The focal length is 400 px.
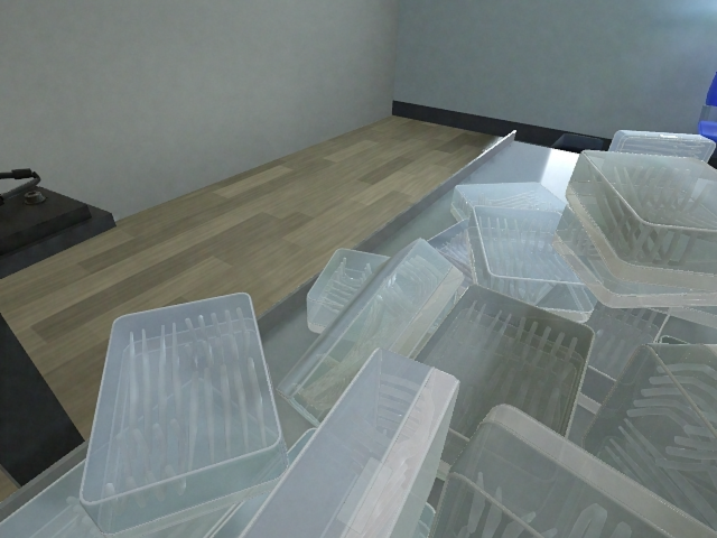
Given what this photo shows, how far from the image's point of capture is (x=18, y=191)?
292mm

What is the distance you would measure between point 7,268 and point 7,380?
10.0cm

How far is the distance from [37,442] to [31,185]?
213mm

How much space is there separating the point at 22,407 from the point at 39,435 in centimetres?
3.6

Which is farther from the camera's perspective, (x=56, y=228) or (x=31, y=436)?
(x=31, y=436)

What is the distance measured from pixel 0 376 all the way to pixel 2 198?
13.1 cm

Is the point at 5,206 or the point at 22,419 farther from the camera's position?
the point at 22,419

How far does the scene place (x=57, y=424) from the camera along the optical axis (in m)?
0.344

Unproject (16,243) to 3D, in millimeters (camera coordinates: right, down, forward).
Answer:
(-227, -17, 262)

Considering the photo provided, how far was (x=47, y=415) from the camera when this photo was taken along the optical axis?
334 millimetres

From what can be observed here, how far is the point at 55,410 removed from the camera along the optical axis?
33.9 cm

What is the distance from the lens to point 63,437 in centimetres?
35.3

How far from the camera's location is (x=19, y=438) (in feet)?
1.046

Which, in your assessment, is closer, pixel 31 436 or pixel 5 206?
pixel 5 206

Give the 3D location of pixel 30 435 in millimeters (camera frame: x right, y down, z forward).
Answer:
(-271, 137, 326)

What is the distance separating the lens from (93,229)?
299 millimetres

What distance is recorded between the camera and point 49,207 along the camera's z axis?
11.40 inches

